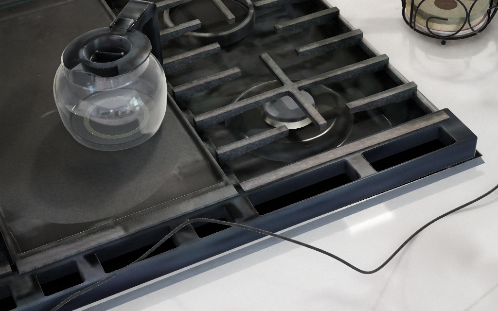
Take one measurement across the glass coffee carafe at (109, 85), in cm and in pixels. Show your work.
Physical size ≈ 13.5 cm
Opposite edges: (102, 27), (118, 150)
Size in pixels = √((118 − 102)² + (150 − 27)²) = 124 px
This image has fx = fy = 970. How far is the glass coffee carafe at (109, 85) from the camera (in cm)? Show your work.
Depth = focal length × physical size / size in pixels = 970 × 13.5 / 124 = 105.6 cm
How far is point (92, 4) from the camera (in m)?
1.268
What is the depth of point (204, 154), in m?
1.038
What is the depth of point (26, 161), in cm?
104.3
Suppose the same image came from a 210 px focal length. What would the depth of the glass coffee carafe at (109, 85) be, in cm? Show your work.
Depth = focal length × physical size / size in pixels = 210 × 13.5 / 124 = 22.9 cm
